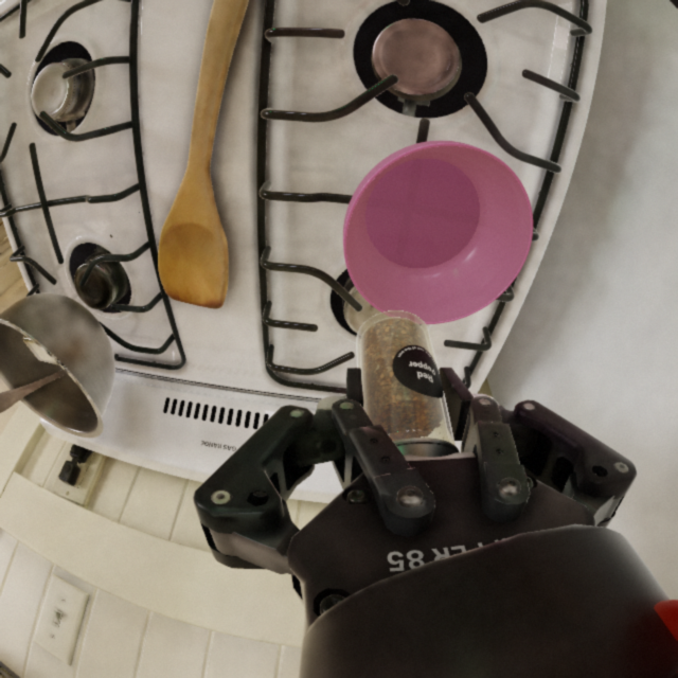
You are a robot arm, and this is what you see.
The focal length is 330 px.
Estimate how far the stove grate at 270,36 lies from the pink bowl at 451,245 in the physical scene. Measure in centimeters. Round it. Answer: 19 cm.
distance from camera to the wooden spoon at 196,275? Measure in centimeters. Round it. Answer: 27 cm.
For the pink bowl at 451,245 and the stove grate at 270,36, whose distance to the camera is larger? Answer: The pink bowl.
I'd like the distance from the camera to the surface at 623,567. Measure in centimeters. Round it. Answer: 3 cm.
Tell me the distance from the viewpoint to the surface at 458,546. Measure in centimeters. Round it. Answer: 6 cm.
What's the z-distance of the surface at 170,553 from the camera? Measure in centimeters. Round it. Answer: 31 cm.
